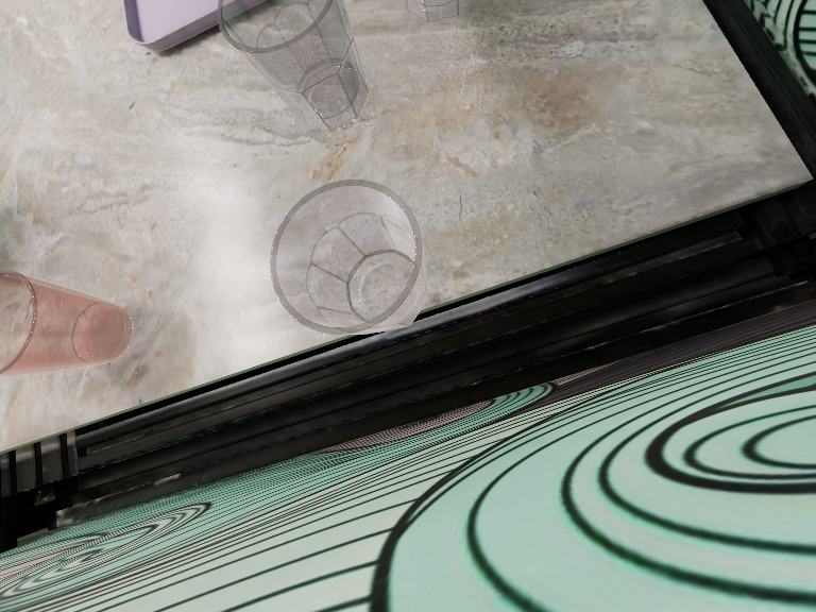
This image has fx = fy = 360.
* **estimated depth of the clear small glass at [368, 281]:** 26.8 cm
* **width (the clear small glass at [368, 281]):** 8.4 cm
